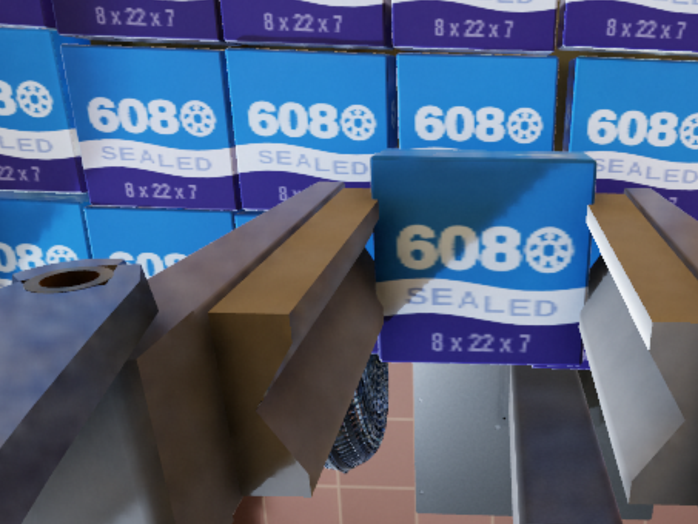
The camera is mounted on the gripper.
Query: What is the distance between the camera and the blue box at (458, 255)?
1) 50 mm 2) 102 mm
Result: 2
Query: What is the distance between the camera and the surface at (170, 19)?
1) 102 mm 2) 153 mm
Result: 2
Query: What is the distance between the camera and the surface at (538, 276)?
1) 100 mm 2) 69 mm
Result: 1
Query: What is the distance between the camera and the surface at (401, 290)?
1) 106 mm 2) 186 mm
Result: 1
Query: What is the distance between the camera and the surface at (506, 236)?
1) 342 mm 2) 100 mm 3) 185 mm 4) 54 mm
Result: 2
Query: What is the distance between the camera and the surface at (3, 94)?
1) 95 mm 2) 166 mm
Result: 2
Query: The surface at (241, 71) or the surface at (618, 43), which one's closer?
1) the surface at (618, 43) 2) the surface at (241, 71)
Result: 1
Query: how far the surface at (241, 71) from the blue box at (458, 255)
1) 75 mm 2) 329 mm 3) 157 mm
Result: 1
